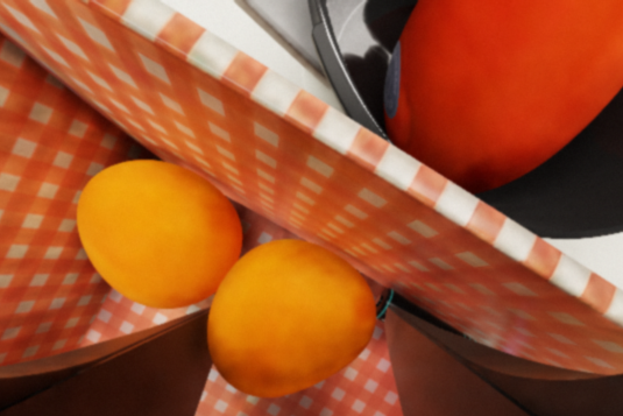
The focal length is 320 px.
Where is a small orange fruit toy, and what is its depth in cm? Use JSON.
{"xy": [302, 291], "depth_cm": 10.0}
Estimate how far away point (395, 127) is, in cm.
10.7
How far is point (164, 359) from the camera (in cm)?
8.5
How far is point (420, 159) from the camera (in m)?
0.102
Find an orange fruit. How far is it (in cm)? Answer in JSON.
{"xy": [154, 209], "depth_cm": 9.3}
